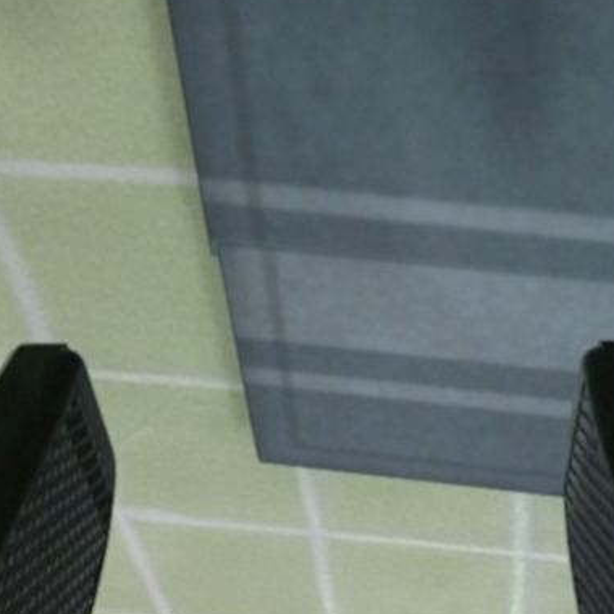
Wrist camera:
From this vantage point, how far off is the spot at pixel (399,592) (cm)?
23.2 cm
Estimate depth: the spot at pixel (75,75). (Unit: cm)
13.8 cm
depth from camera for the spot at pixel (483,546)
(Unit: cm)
21.1 cm
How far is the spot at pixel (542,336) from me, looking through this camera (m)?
0.150 m
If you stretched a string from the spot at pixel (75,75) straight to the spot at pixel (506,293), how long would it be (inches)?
2.4 in
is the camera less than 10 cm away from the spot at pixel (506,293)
No
